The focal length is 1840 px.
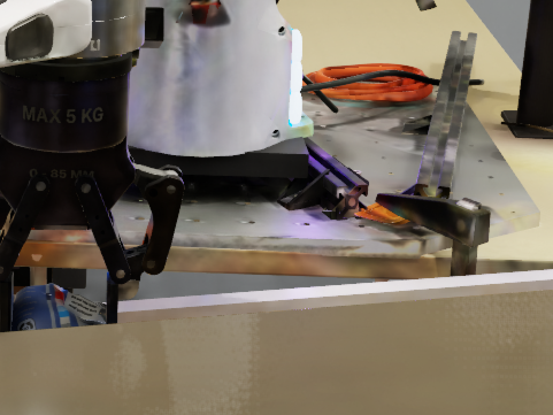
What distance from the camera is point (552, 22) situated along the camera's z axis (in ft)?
5.28

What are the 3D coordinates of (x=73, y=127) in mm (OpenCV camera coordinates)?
(-111, -44, 1003)

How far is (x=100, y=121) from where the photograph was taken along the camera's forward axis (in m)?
1.01

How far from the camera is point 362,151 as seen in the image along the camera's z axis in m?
1.51

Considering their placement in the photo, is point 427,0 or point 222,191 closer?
point 222,191

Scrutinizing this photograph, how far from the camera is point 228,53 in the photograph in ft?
4.38

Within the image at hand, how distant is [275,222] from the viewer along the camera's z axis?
52.40 inches

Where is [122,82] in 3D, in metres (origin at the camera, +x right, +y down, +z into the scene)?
(-0.086, -0.070, 1.018)

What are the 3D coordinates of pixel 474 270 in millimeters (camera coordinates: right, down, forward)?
(139, 44, 1302)

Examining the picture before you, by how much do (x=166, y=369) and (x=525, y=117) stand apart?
0.74 m

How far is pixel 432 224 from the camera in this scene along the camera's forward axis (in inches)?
51.65

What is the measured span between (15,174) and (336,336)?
0.664 ft

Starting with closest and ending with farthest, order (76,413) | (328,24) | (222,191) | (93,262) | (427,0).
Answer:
(76,413) < (93,262) < (222,191) < (427,0) < (328,24)

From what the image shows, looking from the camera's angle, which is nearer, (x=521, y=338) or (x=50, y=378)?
(x=50, y=378)

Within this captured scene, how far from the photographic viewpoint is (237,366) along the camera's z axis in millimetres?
986

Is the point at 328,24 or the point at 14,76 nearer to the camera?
the point at 14,76

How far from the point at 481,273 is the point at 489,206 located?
0.09 metres

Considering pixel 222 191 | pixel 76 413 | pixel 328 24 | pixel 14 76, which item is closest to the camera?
pixel 76 413

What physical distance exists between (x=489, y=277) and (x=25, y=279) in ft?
1.11

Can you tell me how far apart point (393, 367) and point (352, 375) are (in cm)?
2.7

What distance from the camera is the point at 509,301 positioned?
1.10 meters

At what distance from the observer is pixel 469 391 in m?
0.97

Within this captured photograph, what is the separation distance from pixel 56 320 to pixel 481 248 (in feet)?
1.27
